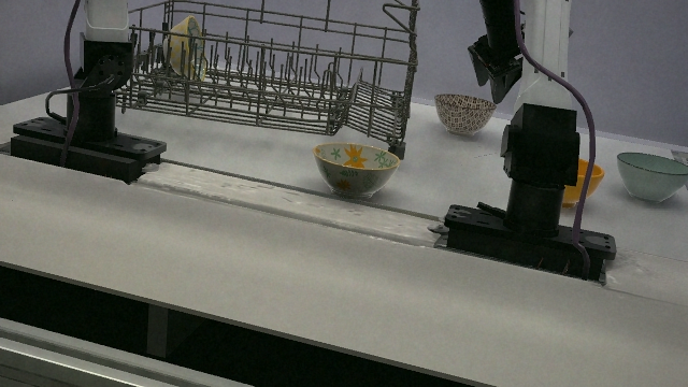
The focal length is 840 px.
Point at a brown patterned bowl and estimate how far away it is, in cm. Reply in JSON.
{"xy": [450, 109], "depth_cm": 152.1}
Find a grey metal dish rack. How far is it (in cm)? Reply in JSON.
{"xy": [397, 100], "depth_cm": 158.5}
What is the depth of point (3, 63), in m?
1.395
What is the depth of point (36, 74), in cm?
148.4
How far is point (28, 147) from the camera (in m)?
1.133
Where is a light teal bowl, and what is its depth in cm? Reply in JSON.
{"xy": [646, 178], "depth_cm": 126.8}
